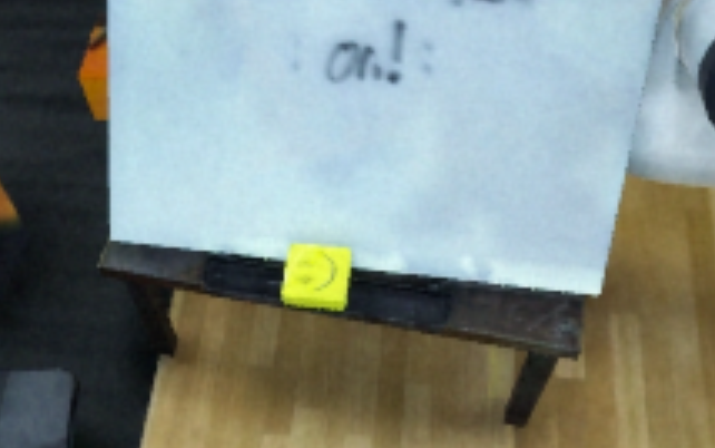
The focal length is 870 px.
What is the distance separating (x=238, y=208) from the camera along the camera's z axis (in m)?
0.72

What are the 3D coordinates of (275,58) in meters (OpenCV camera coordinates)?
(-0.065, -0.127, 0.680)

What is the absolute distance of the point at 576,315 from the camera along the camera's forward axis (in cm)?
71.1

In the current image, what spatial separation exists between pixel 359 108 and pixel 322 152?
1.73 inches

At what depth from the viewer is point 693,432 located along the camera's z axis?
2.838 ft

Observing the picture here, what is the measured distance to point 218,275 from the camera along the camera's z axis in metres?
0.72

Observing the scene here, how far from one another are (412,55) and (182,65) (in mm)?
177

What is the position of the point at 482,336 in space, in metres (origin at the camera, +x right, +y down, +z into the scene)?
(0.095, 0.088, 0.704)

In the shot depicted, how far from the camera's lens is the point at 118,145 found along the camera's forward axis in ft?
2.32

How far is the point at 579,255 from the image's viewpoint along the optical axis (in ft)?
2.32

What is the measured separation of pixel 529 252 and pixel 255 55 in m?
0.26

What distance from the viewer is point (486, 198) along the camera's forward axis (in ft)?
2.30

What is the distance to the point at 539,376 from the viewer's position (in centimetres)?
76.5
